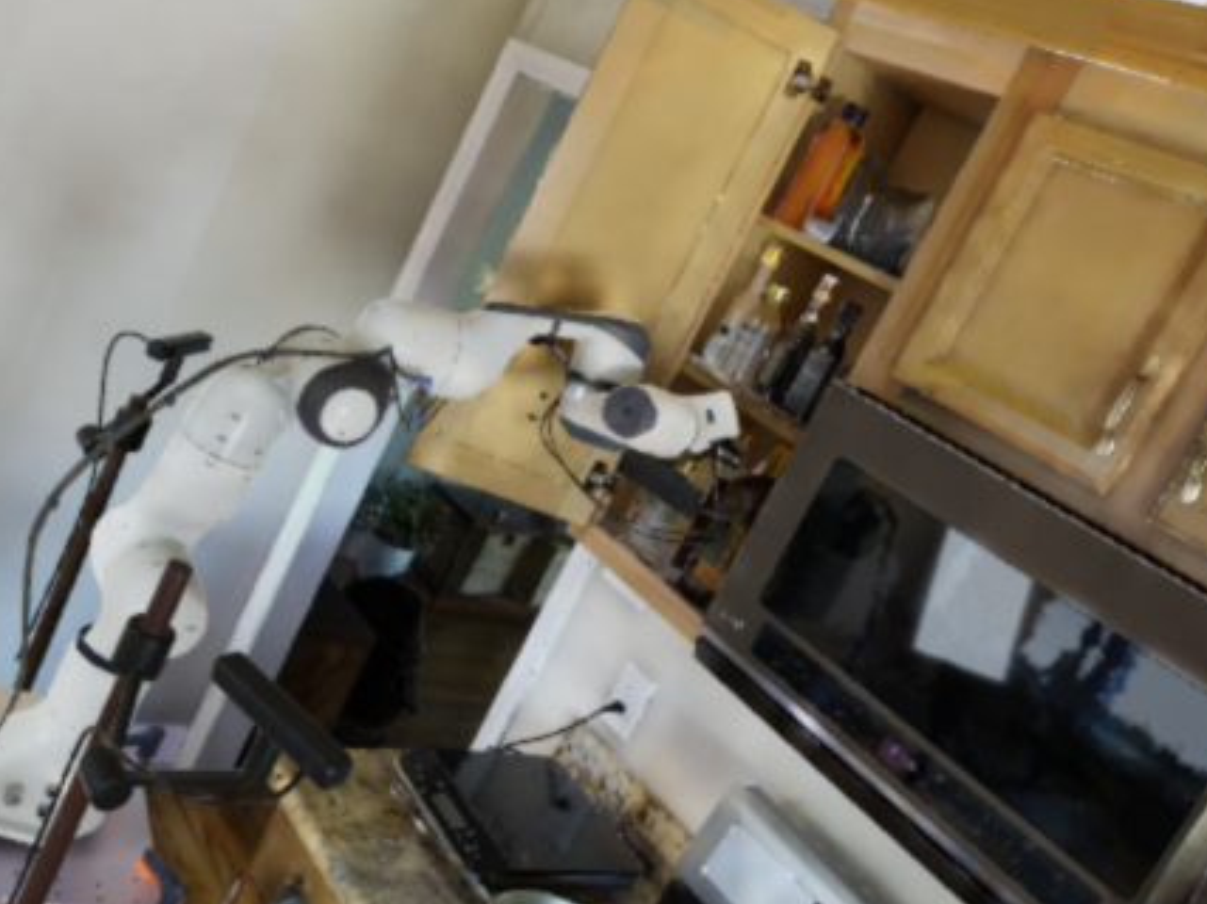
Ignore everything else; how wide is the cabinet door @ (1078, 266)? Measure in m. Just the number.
0.32
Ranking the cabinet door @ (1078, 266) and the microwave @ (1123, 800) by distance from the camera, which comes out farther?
cabinet door
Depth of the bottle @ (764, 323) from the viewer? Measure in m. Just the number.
1.95
